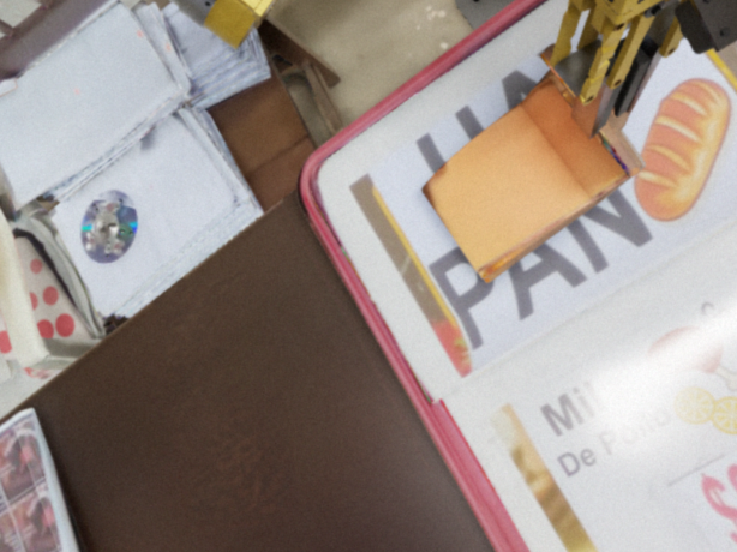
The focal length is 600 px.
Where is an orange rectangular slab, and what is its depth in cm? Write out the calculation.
Pixel: (522, 205)
Opposite edges: (495, 121), (574, 220)
Span in pixels = √((574 − 495)² + (220 − 121)²) = 127 px
Real span ≈ 10.8 cm
Distance = focal length × real span / span in pixels = 600 × 10.8 / 127 = 51.0 cm
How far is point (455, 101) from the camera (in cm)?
55.9
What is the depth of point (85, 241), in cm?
98.5
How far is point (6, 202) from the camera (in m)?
1.156
